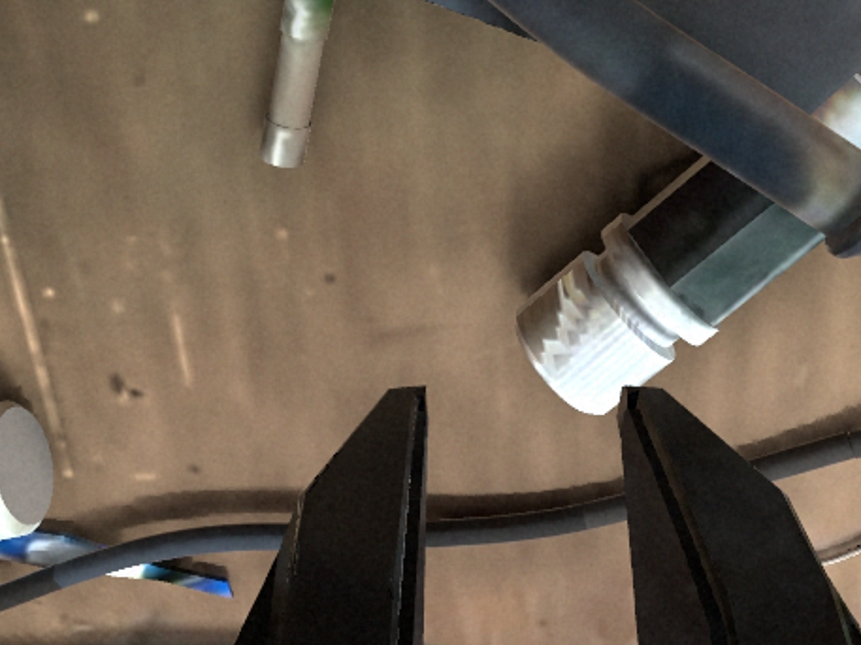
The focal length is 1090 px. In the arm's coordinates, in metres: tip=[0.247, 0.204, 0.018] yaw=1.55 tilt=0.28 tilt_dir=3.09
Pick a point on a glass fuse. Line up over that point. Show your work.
Glass fuse: pixel (311, 23)
Spot straight below the gripper: (502, 238)
Error right in the image ≈ -0.021 m
Error up in the image ≈ 0.028 m
Image right, in the arm's axes = (cos(yaw), sin(yaw)) = (cos(1.55), sin(1.55)) = (0.021, 1.000)
Image up, in the arm's axes = (-sin(yaw), cos(yaw)) = (-1.000, 0.021)
Move = error right × image right + error up × image up = -0.021 × (0.021, 1.000) + 0.028 × (-1.000, 0.021) = (-0.028, -0.020) m
Target = tip + move = (0.247, 0.204) + (-0.028, -0.020) = (0.219, 0.184) m
Length of the move = √((-0.028)² + (-0.020)²) = 0.034 m
Lined up before moving (within 0.02 m)? 0.034 ≥ 0.02, so no
